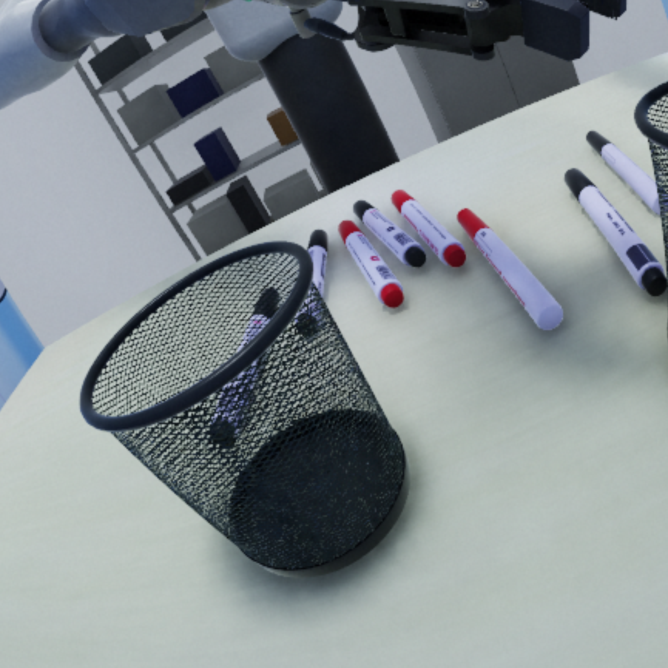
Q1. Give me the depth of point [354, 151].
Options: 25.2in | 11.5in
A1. 25.2in

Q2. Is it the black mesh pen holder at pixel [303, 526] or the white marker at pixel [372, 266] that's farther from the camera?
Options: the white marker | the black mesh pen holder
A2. the white marker

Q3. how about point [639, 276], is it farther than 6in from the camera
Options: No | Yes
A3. Yes

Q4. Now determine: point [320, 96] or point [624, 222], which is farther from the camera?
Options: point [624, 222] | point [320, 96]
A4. point [320, 96]

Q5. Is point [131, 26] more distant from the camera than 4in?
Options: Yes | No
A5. Yes

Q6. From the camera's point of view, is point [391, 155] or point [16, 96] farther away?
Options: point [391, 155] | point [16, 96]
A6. point [391, 155]

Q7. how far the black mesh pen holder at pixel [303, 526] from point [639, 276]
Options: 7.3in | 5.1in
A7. 7.3in

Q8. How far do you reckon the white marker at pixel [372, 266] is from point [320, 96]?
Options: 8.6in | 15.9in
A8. 15.9in

